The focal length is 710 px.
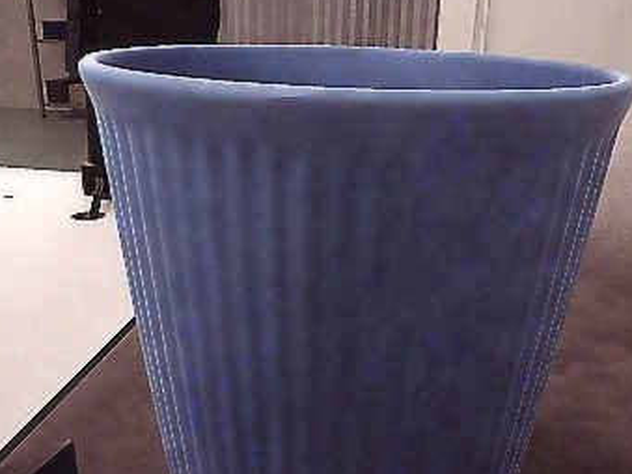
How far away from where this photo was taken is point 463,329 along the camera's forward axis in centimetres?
8.8

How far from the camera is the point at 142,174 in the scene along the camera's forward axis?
91mm

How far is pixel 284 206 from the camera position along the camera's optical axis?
81 millimetres

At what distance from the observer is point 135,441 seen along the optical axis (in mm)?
197

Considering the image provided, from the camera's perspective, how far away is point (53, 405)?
0.224 m

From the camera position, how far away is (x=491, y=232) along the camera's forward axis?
84mm

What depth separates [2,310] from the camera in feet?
0.939

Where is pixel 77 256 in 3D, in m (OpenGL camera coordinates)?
(-0.116, -0.011, -0.350)

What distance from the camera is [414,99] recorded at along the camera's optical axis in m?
0.074

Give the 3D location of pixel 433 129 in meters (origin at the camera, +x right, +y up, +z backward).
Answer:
(0.013, 0.011, -0.076)

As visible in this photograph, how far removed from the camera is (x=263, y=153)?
0.079 m

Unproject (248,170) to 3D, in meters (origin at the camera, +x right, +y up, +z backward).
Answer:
(-0.007, 0.007, -0.081)
